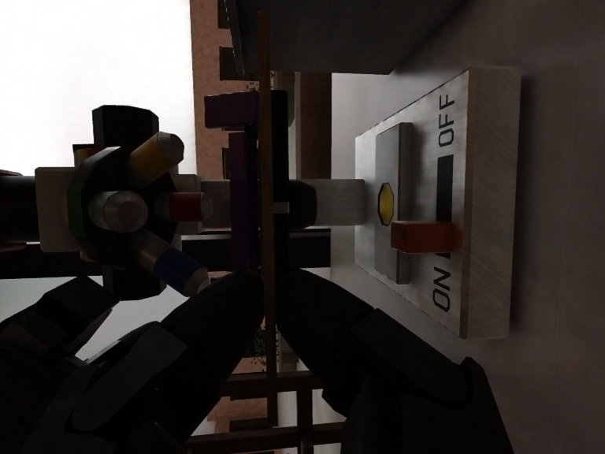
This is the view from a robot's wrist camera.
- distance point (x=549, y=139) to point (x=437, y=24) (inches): 4
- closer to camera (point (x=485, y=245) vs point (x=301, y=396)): point (x=485, y=245)
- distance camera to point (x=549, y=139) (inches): 5
